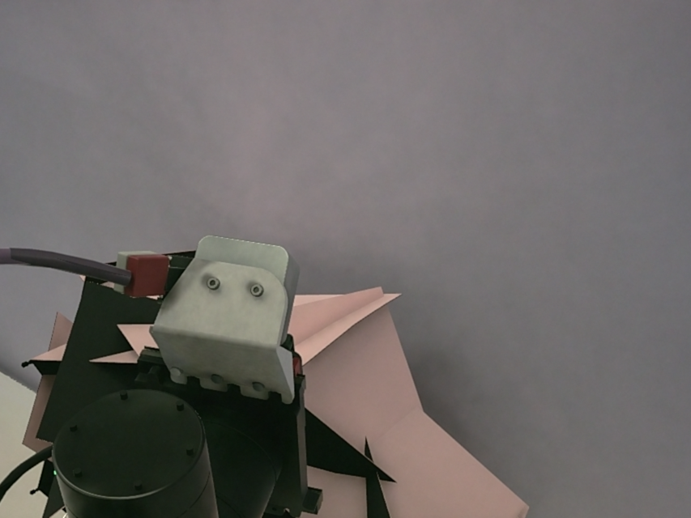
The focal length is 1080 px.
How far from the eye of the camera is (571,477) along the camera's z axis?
2.498ft

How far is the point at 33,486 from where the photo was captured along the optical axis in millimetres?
1074

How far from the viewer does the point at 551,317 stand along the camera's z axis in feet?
2.315

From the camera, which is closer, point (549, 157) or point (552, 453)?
point (549, 157)

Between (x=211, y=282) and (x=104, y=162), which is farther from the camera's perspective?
(x=104, y=162)

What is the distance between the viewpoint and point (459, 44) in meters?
0.651

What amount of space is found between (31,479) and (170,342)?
688 millimetres

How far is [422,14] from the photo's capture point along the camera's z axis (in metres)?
0.657

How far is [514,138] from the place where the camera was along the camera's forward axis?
65.8 centimetres

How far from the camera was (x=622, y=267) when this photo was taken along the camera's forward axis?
2.147 feet

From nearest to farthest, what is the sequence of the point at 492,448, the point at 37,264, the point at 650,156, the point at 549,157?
the point at 37,264, the point at 650,156, the point at 549,157, the point at 492,448

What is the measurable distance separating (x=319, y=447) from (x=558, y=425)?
20.1cm

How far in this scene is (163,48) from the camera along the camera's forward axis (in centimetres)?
81.3

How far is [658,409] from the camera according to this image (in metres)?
0.688

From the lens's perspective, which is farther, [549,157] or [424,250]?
[424,250]

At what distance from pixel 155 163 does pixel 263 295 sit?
459 millimetres

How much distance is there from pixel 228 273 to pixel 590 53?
0.867 ft

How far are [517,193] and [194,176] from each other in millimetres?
294

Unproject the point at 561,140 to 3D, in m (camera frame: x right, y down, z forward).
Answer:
(0.127, -0.070, 0.639)

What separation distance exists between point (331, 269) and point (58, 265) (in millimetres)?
399

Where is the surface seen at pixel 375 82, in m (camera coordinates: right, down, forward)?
(0.020, -0.115, 0.704)

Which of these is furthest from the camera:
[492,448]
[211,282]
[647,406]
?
[492,448]

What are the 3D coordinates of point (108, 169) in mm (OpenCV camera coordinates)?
(-205, -77, 928)
